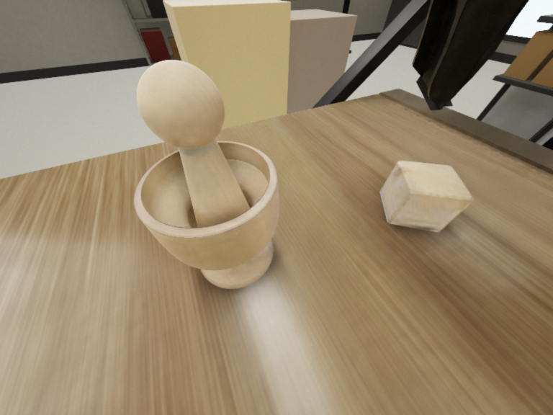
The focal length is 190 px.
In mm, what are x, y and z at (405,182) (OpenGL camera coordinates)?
(72, 14, -105)

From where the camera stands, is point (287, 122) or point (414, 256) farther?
point (287, 122)

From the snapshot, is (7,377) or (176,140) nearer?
(176,140)

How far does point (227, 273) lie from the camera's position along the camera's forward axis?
0.092 meters

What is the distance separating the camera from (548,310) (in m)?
0.089

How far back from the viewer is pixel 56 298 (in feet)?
0.305

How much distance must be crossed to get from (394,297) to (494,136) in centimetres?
21.7

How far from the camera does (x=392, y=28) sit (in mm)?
216

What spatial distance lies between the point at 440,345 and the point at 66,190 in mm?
246

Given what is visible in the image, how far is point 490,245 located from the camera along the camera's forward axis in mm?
111

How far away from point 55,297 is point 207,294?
75 mm

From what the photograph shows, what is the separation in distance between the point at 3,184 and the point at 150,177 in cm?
18.3

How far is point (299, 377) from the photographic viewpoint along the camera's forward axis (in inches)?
2.92

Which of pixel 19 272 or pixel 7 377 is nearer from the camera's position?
pixel 7 377

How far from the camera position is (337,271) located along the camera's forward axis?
101 millimetres

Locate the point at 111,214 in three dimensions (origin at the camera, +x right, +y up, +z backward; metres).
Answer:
(-0.111, -0.005, -0.126)

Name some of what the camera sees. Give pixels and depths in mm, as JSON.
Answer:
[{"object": "wooden cube", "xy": [438, 198], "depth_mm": 98}]

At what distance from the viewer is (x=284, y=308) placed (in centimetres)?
9.0
